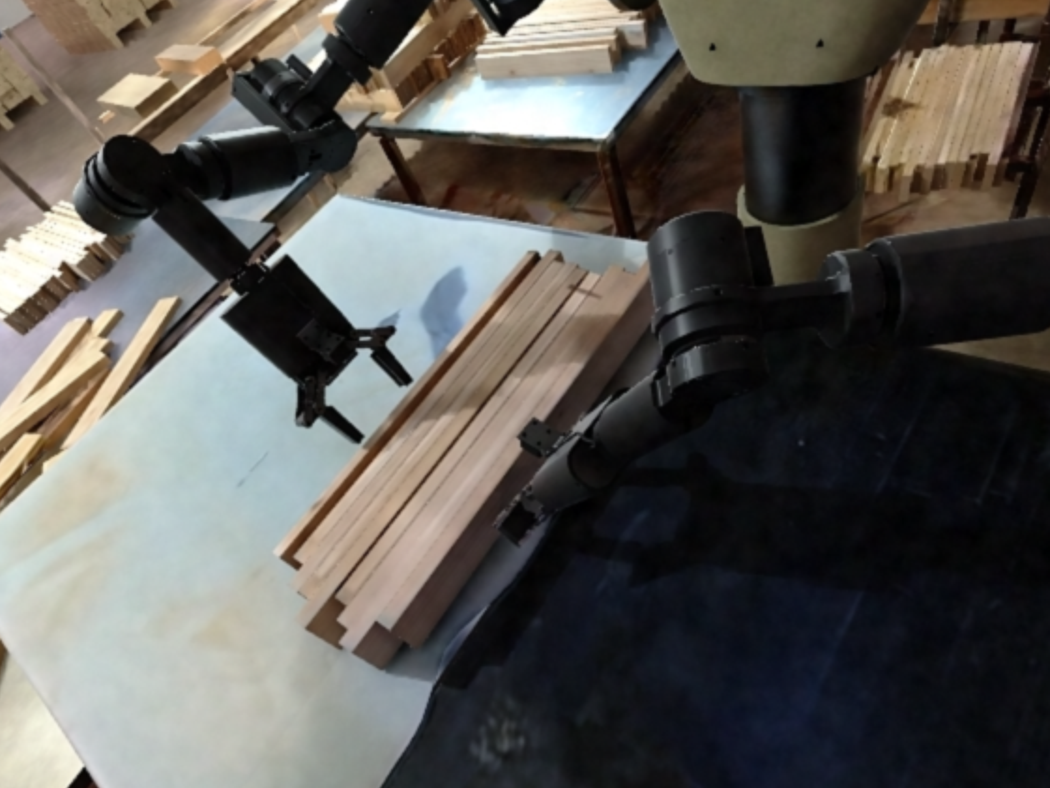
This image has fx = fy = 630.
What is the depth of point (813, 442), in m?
0.654
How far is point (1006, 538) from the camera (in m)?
0.546
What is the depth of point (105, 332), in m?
1.752
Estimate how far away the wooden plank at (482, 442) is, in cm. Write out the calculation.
Real size ≈ 52.0 cm
Edge pixels: (342, 625), (618, 266)
Size in the image = √((618 − 342)² + (625 − 266)²) = 453 px
Distance = focal length × real size / size in the image = 630 × 52.0 / 453 = 72.3 cm
